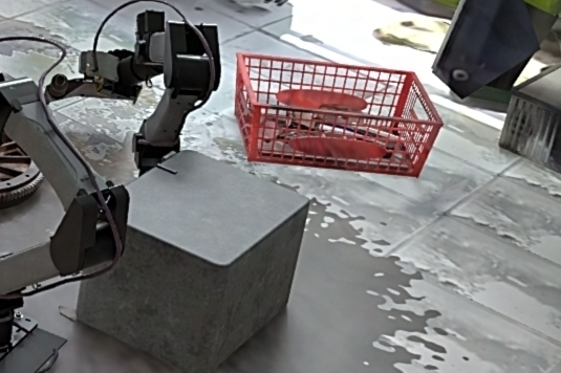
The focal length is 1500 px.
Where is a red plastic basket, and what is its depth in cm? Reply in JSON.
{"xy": [353, 148], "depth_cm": 315.7}
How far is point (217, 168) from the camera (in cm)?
262.7
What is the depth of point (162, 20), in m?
2.97
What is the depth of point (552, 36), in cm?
394.3
